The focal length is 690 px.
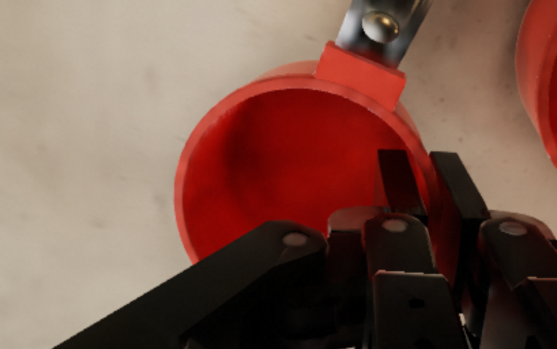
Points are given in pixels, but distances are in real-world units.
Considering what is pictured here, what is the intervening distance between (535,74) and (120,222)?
0.438ft

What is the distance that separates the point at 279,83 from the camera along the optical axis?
0.15 meters

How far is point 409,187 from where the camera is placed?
0.14m

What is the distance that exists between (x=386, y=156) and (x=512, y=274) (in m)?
0.06

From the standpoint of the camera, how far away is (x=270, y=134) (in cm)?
18.4

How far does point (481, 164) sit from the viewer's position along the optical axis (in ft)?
0.71

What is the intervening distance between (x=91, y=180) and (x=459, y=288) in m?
0.13

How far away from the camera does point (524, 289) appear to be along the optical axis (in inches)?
3.99

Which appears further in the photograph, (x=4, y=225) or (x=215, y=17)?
(x=4, y=225)

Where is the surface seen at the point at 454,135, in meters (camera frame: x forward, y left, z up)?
(0.212, -0.054, 0.012)

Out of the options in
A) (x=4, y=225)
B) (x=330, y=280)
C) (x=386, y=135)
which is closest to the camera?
(x=330, y=280)

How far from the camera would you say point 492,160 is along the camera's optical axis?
8.46 inches

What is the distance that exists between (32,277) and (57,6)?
92 mm

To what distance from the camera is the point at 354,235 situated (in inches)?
5.20

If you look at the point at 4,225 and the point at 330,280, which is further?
the point at 4,225

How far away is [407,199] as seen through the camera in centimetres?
13.9

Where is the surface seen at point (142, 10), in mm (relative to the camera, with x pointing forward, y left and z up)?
(197, 39, 47)

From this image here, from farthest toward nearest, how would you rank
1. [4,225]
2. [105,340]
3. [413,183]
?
[4,225] → [413,183] → [105,340]

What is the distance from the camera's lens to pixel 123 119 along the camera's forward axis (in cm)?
21.0

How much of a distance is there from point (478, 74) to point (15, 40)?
136mm

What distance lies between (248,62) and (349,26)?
0.07m

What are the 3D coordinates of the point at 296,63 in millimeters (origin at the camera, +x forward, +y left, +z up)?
(167, -4, 27)

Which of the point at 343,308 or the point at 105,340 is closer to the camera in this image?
the point at 105,340
